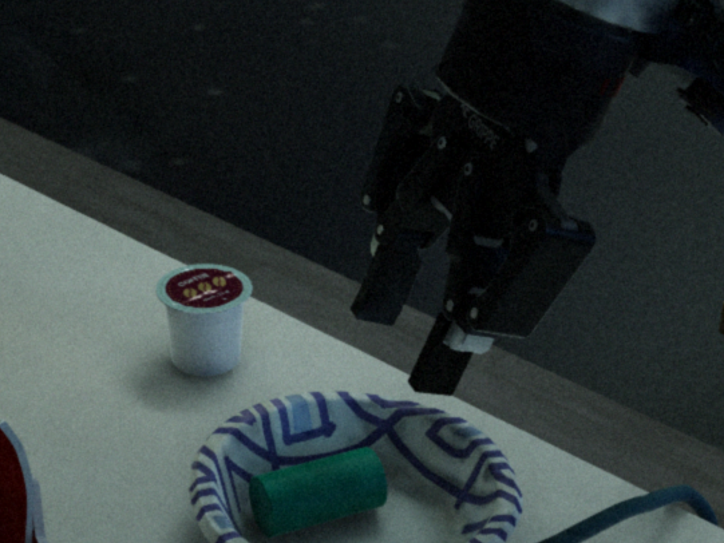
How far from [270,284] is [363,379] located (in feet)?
5.835

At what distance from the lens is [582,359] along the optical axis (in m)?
2.491

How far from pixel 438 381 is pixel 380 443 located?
0.344ft

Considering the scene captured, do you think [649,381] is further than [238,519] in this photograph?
Yes

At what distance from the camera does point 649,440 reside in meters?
2.310

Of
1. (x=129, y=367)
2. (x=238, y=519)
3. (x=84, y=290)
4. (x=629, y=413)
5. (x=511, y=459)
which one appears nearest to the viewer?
(x=238, y=519)

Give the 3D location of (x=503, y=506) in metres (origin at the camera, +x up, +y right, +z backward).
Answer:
(-0.105, 0.064, -0.728)

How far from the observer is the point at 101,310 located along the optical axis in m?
0.927

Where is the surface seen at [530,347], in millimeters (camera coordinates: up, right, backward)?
(-117, 261, -2515)

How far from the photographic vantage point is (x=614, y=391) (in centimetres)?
241.8

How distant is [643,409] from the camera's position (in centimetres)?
237.9

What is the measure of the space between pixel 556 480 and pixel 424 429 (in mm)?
73

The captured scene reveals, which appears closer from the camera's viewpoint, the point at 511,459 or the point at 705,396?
the point at 511,459

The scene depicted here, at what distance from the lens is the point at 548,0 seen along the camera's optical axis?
0.643 meters

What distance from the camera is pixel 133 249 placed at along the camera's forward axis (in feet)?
3.245

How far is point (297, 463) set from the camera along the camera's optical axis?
79.4 centimetres

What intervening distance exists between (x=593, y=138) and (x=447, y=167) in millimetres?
65

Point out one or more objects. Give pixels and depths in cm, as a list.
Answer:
- coffee pod [220, 301]: 85.4 cm
